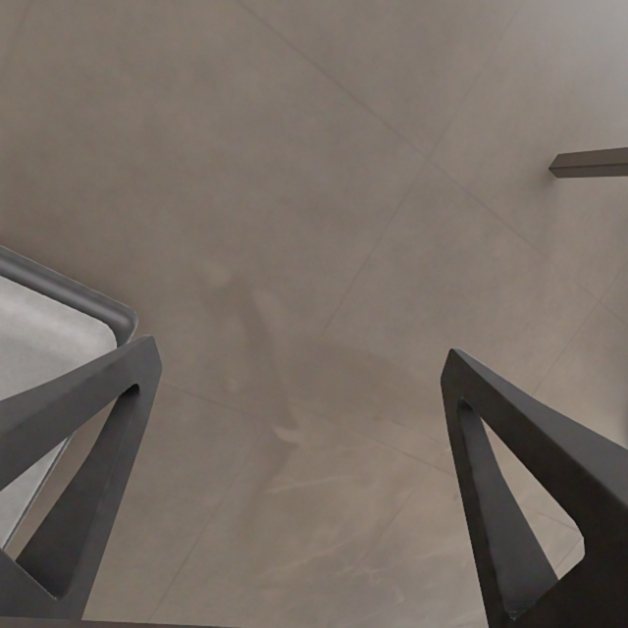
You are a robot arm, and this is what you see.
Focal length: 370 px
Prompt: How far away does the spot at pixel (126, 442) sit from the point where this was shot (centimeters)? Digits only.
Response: 9.9

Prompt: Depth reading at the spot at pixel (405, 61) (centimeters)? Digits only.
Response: 62.5

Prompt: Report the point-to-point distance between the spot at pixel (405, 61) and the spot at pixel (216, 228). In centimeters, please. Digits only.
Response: 42.6

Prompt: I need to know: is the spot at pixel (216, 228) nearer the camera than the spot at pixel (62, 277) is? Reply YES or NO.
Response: NO

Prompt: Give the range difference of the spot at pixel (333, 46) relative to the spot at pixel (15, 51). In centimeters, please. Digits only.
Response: 9.8

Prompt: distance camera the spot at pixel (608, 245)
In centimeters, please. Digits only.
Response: 87.1

